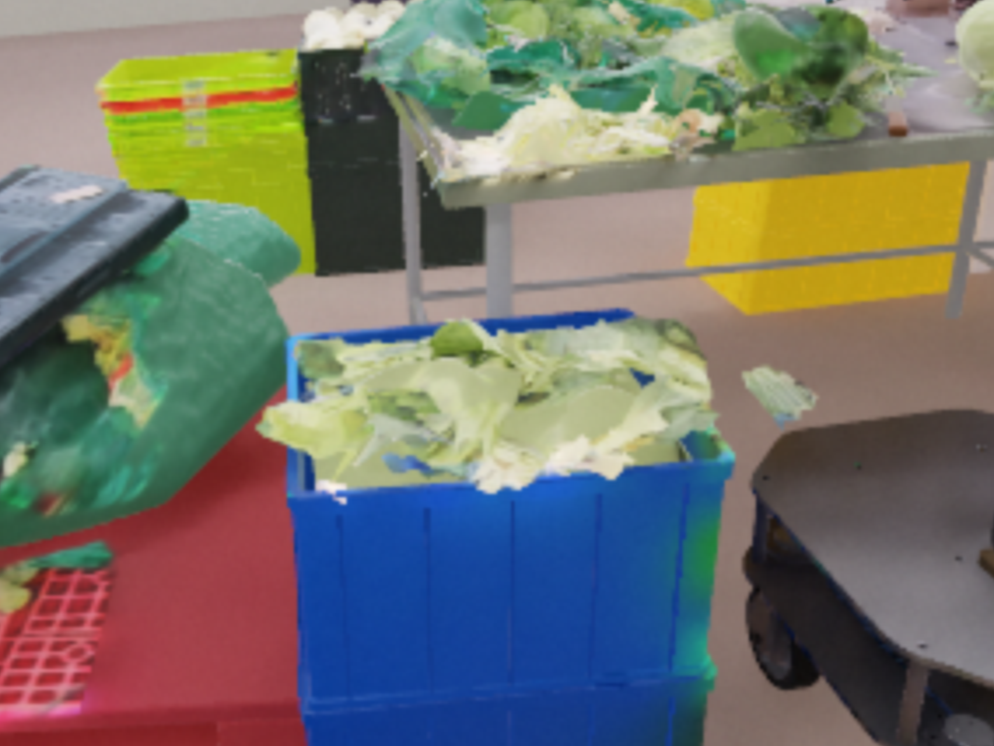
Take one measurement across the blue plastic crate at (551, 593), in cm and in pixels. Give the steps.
Physical size ≈ 49.1 cm
Edge pixels: (297, 578), (717, 558)
Size in pixels = √((717 − 297)² + (578 − 558)²) = 420 px
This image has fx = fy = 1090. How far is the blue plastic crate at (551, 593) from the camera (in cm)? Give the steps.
Depth = focal length × physical size / size in pixels = 1090 × 49.1 / 420 = 127.4 cm
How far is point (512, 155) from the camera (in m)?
1.541
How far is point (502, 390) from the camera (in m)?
1.356
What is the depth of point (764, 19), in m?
1.501
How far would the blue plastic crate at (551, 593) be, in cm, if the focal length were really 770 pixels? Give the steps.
Depth = focal length × physical size / size in pixels = 770 × 49.1 / 420 = 90.0 cm
